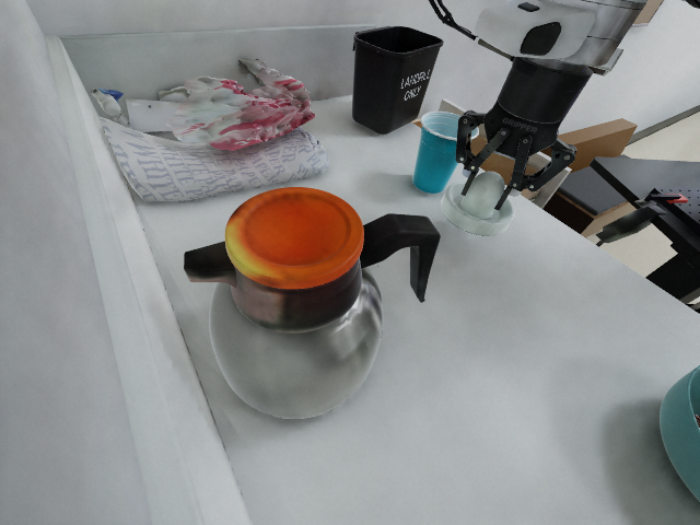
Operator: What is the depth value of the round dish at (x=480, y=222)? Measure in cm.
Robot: 40.8
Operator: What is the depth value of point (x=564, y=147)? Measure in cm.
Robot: 34.7
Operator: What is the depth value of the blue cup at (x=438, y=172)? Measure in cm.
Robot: 52.2
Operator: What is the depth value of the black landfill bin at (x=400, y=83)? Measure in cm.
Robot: 60.6
